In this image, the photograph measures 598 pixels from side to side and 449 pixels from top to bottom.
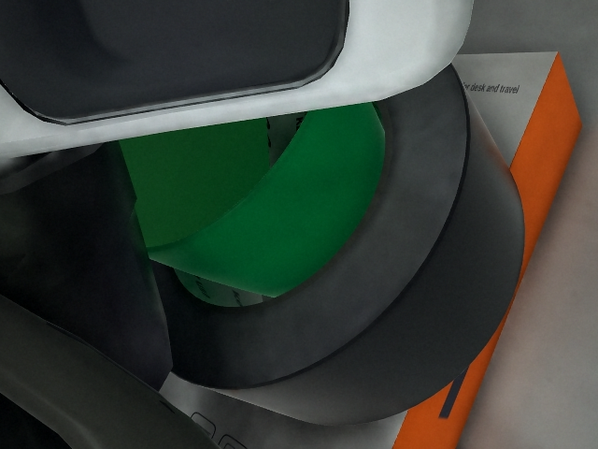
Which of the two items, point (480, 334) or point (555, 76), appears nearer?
point (480, 334)

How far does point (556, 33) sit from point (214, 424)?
212mm

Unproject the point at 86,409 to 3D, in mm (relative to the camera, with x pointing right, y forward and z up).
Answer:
(-18, 45, -16)

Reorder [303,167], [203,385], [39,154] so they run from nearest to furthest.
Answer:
[39,154] < [303,167] < [203,385]

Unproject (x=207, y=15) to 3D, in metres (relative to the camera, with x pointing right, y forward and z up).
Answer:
(-0.008, 0.044, 0.017)

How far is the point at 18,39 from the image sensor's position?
42mm

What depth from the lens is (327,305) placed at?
0.12 m

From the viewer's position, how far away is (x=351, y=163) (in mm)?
122

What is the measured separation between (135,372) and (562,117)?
6.63 inches

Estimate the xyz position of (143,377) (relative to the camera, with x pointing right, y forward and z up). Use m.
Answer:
(-0.027, 0.092, -0.027)

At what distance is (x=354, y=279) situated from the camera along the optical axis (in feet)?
0.39

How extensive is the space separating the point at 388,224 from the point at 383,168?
1.6 cm

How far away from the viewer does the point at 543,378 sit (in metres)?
0.17

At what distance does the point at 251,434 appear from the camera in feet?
0.58

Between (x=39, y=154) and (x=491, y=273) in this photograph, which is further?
(x=491, y=273)

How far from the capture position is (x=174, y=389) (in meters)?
0.20

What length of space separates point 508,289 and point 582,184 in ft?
0.25

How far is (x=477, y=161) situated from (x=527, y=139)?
59 millimetres

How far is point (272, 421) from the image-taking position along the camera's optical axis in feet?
0.57

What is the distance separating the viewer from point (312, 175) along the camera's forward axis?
0.11 metres

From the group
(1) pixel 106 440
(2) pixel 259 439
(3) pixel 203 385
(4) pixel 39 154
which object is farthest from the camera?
(2) pixel 259 439

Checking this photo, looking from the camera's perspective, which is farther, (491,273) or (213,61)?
(491,273)

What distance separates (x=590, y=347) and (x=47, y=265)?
0.17 m
